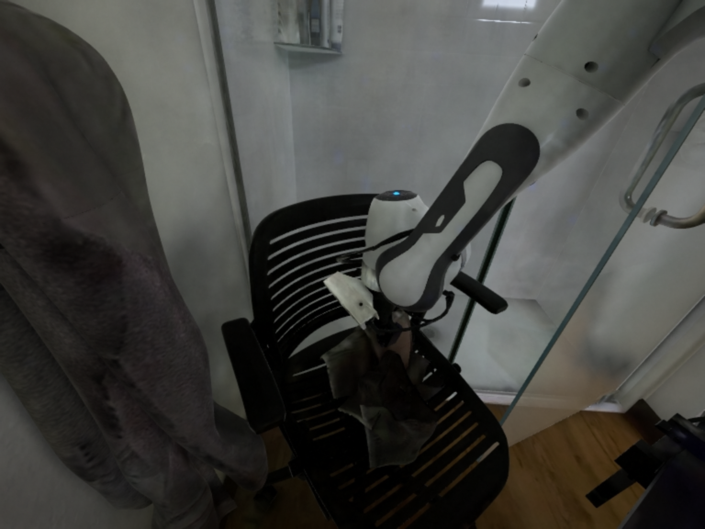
What is the distance between the camera and pixel [622, 405] (inches)? No need to be exact.
47
Compute the depth of the black chair at [270, 376] in camera coordinates. [inches] No need to be exact.
17
Is it pixel [685, 352] or the glass shower door at [619, 301] that's farther from the camera?
pixel [685, 352]
Compared with pixel [336, 359], is pixel [576, 452] farther from the camera?
Yes
